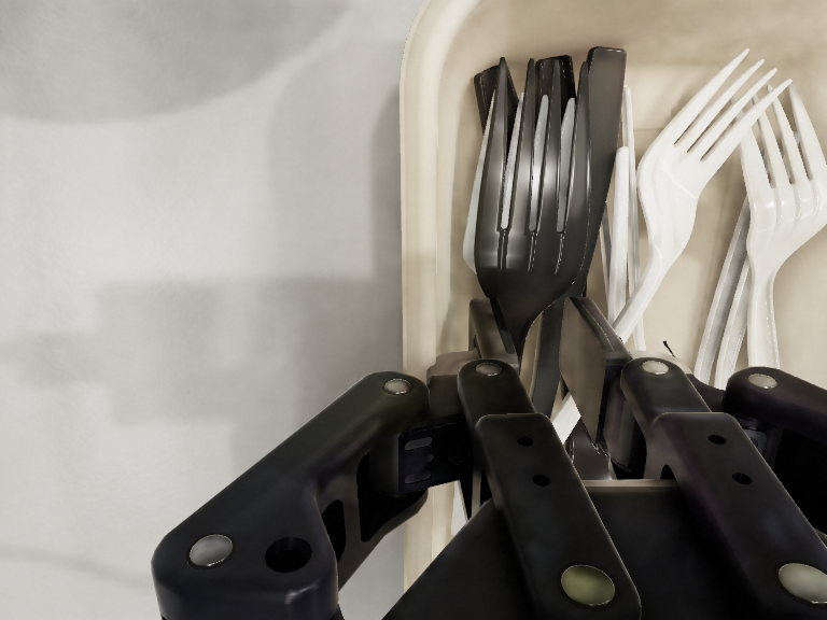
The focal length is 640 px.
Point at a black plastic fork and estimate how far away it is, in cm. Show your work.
Location: (512, 254)
Edges: (477, 211), (589, 222)
Apparent size = √((589 - 477)² + (222 - 211)²) = 113 px
Actual size ≈ 2.7 cm
Depth = focal length × actual size / apparent size = 640 × 2.7 / 113 = 15.3 cm
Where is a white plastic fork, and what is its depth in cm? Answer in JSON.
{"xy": [774, 241], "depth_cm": 18.5}
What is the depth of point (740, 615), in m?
0.076
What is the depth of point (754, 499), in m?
0.085
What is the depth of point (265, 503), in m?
0.090
